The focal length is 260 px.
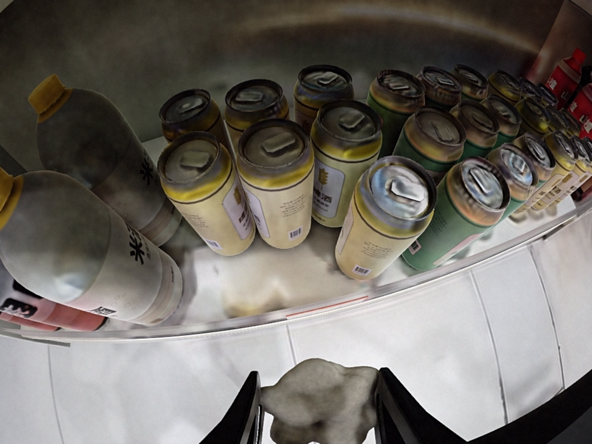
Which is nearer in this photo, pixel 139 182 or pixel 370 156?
pixel 370 156

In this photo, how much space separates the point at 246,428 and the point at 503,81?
478mm

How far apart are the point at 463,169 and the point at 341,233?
131mm

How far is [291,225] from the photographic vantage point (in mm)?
252

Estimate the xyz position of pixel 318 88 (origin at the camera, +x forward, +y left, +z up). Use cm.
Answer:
(22.9, -2.3, 13.2)

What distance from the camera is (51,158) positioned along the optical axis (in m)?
0.140

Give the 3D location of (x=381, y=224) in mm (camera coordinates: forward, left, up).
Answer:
(169, -59, -1)

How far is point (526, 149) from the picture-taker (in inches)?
7.73

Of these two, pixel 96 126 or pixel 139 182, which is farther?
pixel 139 182

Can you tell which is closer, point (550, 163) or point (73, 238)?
point (73, 238)

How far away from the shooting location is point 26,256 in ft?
0.310

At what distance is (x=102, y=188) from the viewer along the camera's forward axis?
19.0 centimetres

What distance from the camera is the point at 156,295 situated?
229 mm

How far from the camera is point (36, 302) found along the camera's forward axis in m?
0.151

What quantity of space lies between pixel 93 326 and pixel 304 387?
0.311 meters

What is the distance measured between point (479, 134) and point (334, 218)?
0.189m

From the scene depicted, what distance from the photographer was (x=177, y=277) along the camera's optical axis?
0.278 meters
